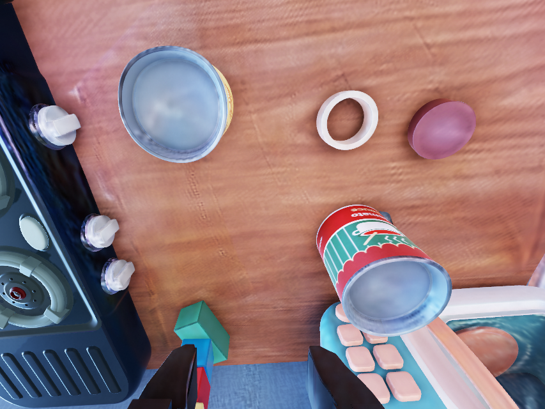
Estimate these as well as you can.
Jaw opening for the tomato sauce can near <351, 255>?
approx. 0.066 m
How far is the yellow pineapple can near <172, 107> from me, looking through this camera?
approx. 0.158 m
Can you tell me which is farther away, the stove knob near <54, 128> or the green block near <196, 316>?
the green block
